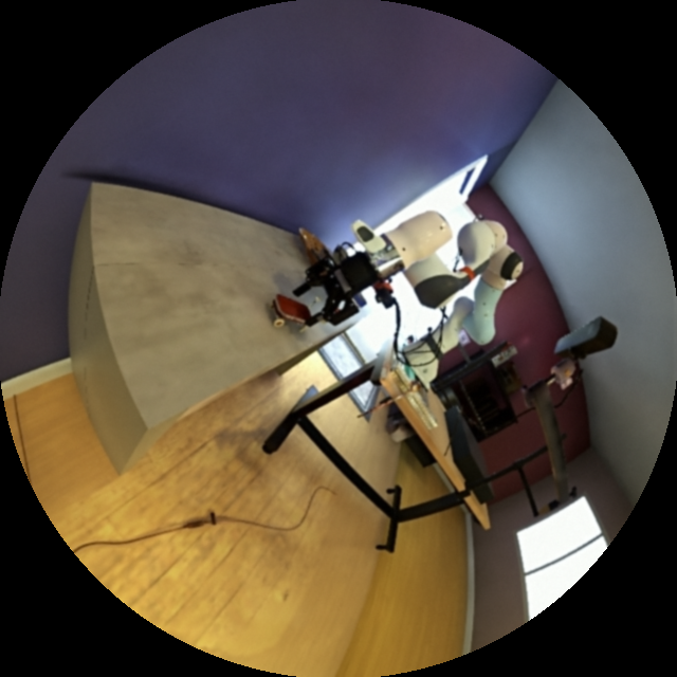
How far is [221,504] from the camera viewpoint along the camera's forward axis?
0.727m

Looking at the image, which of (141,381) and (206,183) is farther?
(206,183)

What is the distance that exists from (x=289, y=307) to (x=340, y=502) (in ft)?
4.428

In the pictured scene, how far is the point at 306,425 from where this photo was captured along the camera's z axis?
1280 mm

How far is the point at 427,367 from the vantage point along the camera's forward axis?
948 millimetres

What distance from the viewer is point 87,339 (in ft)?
0.763

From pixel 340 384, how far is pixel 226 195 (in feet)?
3.027

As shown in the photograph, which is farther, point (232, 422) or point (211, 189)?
point (232, 422)

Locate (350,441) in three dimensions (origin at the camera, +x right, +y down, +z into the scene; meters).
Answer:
(0.096, 0.814, 1.733)

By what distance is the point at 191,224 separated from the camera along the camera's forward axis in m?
0.386

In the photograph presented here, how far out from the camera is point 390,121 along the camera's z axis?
510 mm

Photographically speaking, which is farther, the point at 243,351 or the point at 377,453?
the point at 377,453

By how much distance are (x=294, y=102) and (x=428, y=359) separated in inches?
38.61

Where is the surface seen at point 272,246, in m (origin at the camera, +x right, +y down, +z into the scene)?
(-0.199, -0.276, 0.653)

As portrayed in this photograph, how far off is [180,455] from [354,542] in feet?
3.834

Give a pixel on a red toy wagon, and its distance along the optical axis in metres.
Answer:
(287,308), 0.478 metres

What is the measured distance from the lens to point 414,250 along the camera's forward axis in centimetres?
39.0

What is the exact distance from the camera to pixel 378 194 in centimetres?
101.3
